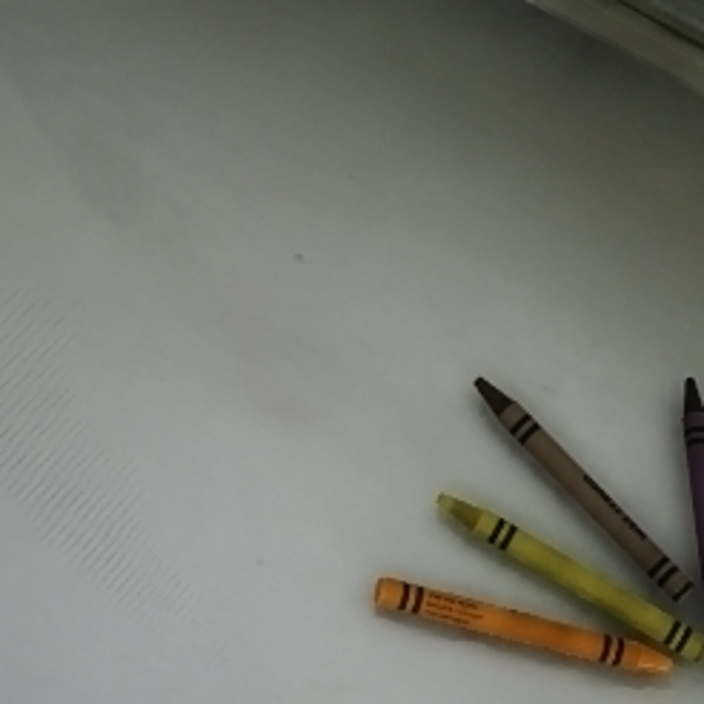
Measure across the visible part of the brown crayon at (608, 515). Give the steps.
Real span: about 9.3 cm
Edge pixels: (475, 378), (686, 595)
Span in the image = sqrt((686 - 475)^2 + (595 - 378)^2) = 303 px
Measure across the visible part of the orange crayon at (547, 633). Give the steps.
Real span: about 9.3 cm
Edge pixels: (375, 589), (672, 666)
Span in the image = sqrt((672 - 375)^2 + (666 - 589)^2) = 307 px
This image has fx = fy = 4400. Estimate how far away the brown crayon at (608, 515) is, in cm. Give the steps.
Depth = focal length * real span / span in the image = 4400 * 9.3 / 303 = 135.0 cm
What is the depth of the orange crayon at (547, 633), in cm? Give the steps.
Depth = focal length * real span / span in the image = 4400 * 9.3 / 307 = 133.3 cm
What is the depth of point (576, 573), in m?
1.314
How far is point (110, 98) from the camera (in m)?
1.357
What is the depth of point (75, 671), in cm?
125.2
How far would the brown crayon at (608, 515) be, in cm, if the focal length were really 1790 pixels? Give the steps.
Depth = focal length * real span / span in the image = 1790 * 9.3 / 303 = 54.9 cm
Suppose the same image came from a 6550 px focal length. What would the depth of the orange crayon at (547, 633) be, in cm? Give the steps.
Depth = focal length * real span / span in the image = 6550 * 9.3 / 307 = 198.4 cm
